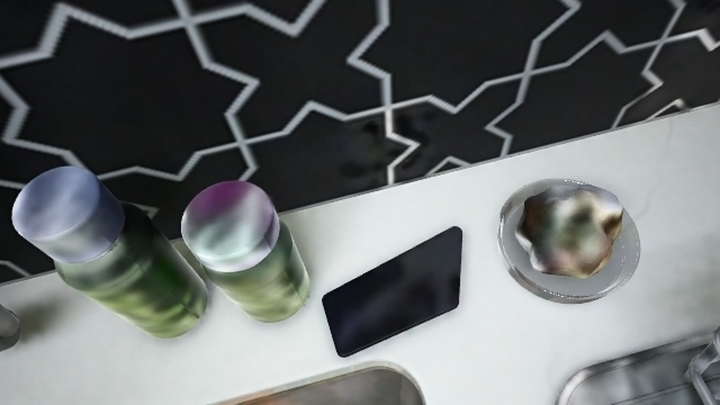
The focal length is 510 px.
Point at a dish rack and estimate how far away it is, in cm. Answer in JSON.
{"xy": [689, 377], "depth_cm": 35.2}
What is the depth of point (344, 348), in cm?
38.5
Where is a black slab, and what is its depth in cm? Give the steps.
Pixel: (387, 306)
Edge pixels: (329, 329), (461, 264)
Size in the image = sqrt((461 - 329)^2 + (329 - 264)^2) = 147 px
Actual size ≈ 11.8 cm
Distance from the camera = focal length * actual size / size in the image = 510 * 11.8 / 147 = 40.9 cm
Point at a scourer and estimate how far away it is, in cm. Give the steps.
Pixel: (555, 228)
Edge pixels: (562, 275), (574, 184)
Size in the image = sqrt((574 - 562)^2 + (275 - 184)^2) = 92 px
Actual size ≈ 7.2 cm
Distance from the camera = focal length * actual size / size in the image = 510 * 7.2 / 92 = 39.9 cm
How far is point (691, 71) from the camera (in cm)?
42.9
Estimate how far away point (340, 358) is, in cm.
38.7
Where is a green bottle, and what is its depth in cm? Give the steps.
Pixel: (262, 276)
Edge pixels: (208, 277), (287, 227)
Size in the image = sqrt((287 - 208)^2 + (277 - 227)^2) = 93 px
Actual size ≈ 6.2 cm
Distance from the camera = focal length * actual size / size in the image = 510 * 6.2 / 93 = 34.0 cm
